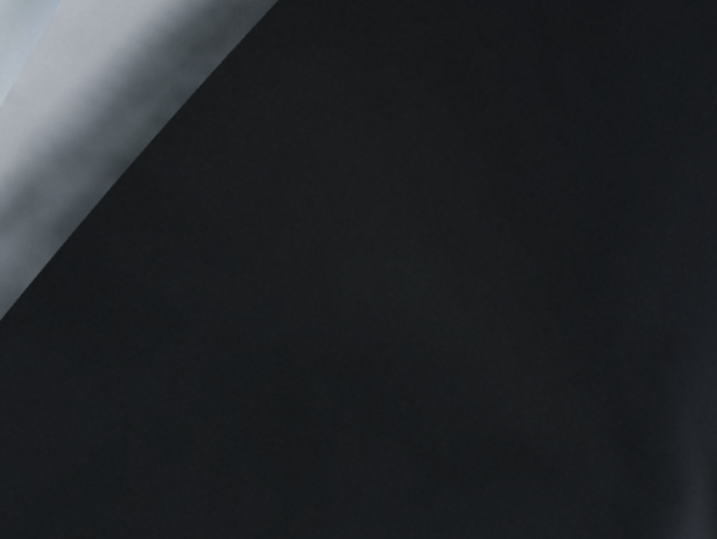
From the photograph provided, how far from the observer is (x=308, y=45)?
18.29 inches

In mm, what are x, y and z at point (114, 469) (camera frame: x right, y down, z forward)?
(-26, 21, 438)

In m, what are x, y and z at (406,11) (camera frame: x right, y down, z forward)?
(0.005, -0.029, 0.467)

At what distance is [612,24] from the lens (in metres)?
0.469

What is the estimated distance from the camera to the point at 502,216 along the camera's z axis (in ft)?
1.470

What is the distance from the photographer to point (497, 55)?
46.4 centimetres

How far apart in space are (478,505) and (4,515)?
0.052m

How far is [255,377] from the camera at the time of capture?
1.442ft

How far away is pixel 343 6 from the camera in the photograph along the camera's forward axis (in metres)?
0.468

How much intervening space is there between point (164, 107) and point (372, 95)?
0.056m

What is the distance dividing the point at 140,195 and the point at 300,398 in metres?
0.033

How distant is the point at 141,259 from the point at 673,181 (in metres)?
0.059

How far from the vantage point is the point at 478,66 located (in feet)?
1.517

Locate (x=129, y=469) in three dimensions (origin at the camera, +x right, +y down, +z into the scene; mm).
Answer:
(-24, 21, 438)

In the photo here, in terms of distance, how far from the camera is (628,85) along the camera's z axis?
46.3 centimetres

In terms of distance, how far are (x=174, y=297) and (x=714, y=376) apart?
59 millimetres

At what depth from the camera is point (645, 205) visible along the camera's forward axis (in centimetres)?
45.1
